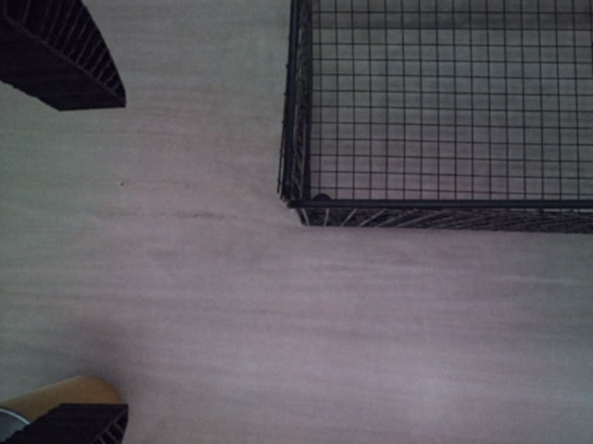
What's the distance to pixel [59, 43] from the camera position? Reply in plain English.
Along the camera's viewing axis, pixel [59, 43] is 12.8 cm out.
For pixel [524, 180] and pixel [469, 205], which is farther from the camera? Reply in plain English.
Of the two, pixel [524, 180] and pixel [469, 205], the farther is pixel [524, 180].
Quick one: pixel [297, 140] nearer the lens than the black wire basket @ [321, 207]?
No
